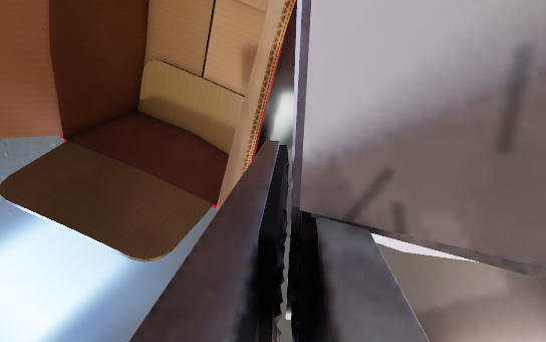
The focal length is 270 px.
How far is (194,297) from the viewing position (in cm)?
2.5

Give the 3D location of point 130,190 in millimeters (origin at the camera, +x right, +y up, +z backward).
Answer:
(-164, -22, -327)

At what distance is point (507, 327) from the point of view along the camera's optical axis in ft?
1.462

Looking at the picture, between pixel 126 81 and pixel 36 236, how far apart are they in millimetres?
585

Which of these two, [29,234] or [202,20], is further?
[29,234]

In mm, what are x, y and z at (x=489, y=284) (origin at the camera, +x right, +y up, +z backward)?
(349, -181, -420)

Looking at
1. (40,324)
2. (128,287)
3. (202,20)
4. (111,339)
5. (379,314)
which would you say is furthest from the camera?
(40,324)

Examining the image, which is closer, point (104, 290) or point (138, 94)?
point (138, 94)

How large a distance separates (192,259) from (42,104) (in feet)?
1.331

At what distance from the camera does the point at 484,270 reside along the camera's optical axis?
0.411m

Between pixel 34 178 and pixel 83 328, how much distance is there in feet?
2.724

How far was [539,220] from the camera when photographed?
0.080ft

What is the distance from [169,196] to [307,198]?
327 mm

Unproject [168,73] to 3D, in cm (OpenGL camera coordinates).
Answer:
(-15.3, 14.3, -40.8)

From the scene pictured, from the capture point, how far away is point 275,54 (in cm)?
15.9

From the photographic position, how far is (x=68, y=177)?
0.321 m

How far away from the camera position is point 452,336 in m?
0.489

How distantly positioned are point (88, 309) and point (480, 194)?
1055mm

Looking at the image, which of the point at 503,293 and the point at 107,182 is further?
the point at 503,293

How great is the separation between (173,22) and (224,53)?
82 mm

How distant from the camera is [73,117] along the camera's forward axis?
0.365 meters

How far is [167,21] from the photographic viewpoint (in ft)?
1.248

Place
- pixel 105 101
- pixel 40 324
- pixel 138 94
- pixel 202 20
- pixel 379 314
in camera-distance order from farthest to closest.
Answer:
pixel 40 324 → pixel 138 94 → pixel 105 101 → pixel 202 20 → pixel 379 314
